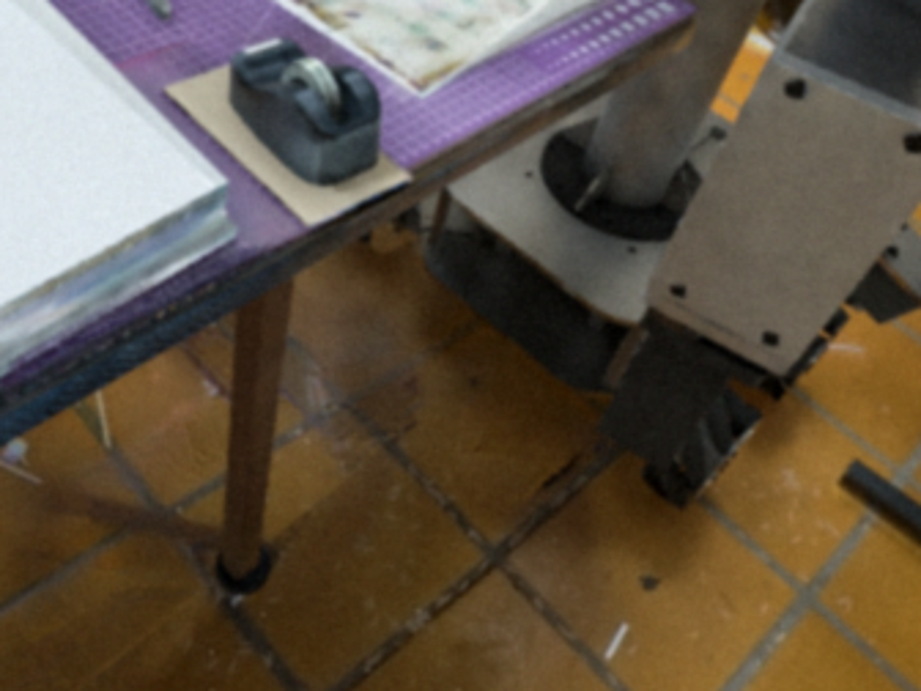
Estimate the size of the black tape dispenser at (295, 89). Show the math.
True size ≈ 10.2 cm
Opposite edges: (252, 46), (372, 167)
Size in pixels = √((372 − 252)² + (167 − 46)²) = 170 px
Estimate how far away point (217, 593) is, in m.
1.163
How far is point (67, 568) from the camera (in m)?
1.154
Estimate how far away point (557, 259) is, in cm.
121.9
